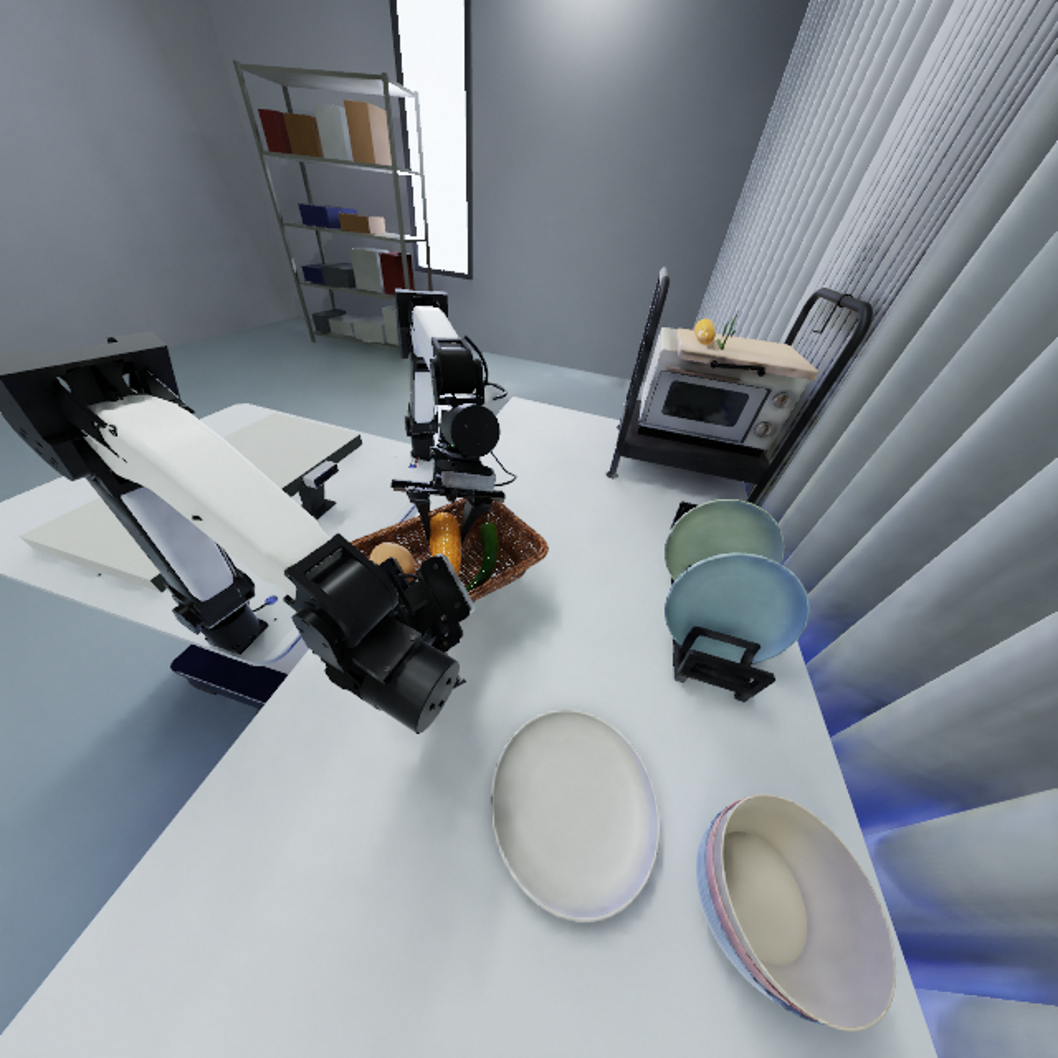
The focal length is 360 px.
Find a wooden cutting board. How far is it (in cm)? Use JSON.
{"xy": [749, 356], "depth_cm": 76.4}
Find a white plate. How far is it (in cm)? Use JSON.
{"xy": [564, 832], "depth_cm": 40.4}
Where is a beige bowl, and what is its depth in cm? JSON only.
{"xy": [838, 981], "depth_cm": 30.3}
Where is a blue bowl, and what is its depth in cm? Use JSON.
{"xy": [744, 969], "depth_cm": 29.7}
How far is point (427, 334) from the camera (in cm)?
50.1
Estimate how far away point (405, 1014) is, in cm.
30.6
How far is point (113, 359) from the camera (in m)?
0.244
